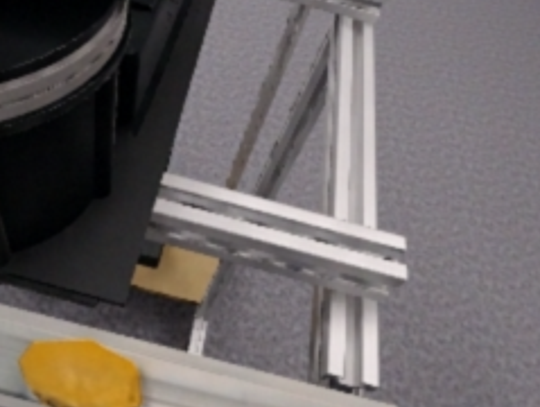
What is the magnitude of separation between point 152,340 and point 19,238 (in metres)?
0.653

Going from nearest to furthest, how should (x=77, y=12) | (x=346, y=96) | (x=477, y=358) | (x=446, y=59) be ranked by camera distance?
(x=77, y=12) → (x=346, y=96) → (x=477, y=358) → (x=446, y=59)

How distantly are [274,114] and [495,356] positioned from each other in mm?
656

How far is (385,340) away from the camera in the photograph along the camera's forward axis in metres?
0.881

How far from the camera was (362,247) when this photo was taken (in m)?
0.194

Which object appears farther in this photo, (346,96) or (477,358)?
(477,358)

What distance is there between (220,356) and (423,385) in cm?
35.0

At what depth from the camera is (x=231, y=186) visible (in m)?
0.850

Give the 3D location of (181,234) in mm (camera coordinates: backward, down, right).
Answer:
(-183, 12, -35)

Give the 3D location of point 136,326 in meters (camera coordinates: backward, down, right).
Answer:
(-0.742, 0.202, -0.220)

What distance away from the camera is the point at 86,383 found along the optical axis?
12.0 centimetres

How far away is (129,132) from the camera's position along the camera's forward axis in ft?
0.591

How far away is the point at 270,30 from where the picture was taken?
52.85 inches

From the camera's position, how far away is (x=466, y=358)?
91.3 cm

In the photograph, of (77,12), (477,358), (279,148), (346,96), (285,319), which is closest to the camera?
(77,12)

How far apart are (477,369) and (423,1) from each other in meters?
1.185

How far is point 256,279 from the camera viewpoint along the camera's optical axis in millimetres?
870

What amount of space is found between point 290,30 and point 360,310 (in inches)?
19.12

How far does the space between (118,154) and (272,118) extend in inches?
38.69

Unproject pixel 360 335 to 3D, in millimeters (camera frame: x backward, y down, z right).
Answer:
(-190, 51, 32)

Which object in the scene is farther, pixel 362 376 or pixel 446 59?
pixel 446 59

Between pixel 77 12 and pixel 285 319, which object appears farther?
pixel 285 319

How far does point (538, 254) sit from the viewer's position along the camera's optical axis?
112.8 centimetres
